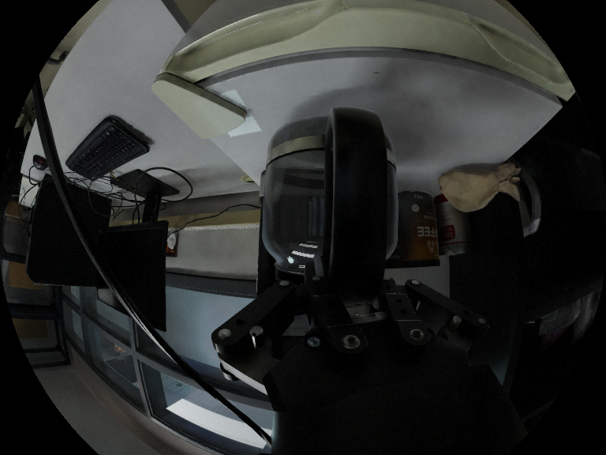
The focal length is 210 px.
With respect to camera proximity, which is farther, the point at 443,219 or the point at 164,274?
the point at 164,274

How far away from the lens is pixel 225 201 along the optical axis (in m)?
0.868

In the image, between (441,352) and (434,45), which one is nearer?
(441,352)

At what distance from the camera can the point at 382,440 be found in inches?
0.83

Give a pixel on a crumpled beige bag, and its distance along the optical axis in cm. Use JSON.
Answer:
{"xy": [470, 189], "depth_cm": 27.3}

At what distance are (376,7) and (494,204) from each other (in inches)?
16.51

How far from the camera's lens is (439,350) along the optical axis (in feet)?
0.204

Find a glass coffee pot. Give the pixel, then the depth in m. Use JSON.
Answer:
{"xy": [315, 189], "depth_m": 0.163}

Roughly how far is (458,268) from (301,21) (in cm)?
62.6

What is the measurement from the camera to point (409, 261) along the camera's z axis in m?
0.389

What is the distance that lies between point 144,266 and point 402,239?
0.731 metres

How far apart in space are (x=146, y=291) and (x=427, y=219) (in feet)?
2.638

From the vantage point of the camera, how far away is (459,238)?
378 mm

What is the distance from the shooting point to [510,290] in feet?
0.793

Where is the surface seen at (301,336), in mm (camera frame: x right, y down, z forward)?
(-3, 169, 297)

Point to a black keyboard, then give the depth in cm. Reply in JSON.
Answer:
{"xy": [110, 155], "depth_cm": 39.7}

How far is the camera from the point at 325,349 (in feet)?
0.227

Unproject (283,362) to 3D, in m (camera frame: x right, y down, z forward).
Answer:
(-0.007, 0.047, 0.063)

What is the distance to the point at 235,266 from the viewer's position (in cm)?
79.8

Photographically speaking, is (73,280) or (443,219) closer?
(443,219)
